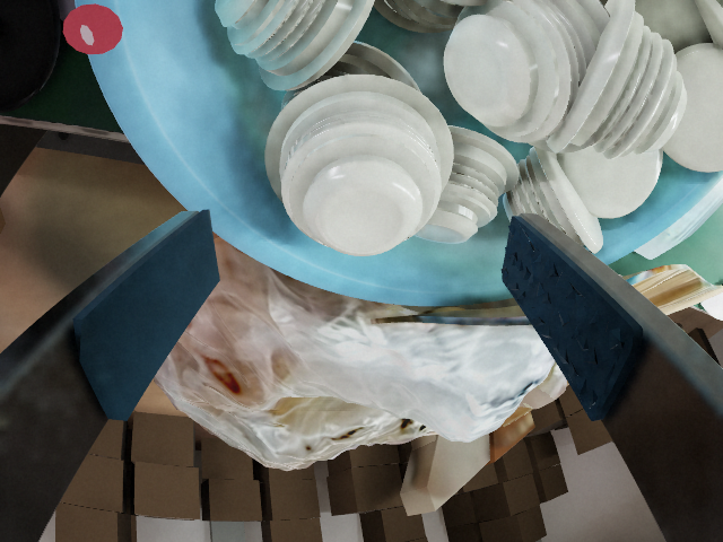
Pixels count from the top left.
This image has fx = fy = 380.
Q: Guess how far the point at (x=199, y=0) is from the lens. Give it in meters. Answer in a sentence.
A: The point at (x=199, y=0) has a depth from the camera of 0.130 m.
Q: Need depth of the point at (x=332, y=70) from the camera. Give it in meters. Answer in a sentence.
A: The depth of the point at (x=332, y=70) is 0.160 m.
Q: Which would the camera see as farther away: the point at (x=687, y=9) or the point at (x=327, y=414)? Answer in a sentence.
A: Between the point at (x=687, y=9) and the point at (x=327, y=414), the object deeper in the scene is the point at (x=327, y=414).
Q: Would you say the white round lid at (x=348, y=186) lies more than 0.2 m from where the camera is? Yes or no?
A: no
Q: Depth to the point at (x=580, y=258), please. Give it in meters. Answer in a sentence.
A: The picture puts the point at (x=580, y=258) at a depth of 0.063 m.
